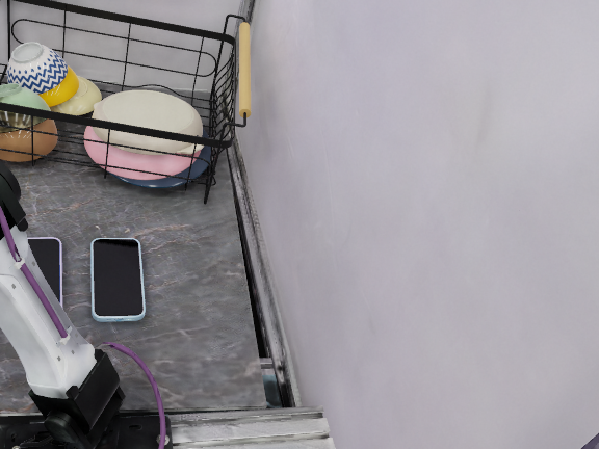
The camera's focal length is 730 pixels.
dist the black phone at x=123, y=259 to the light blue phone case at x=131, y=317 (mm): 108
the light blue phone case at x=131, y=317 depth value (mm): 1030
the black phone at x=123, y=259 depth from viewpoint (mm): 1097
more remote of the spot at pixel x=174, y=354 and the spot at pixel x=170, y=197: spot at pixel x=170, y=197
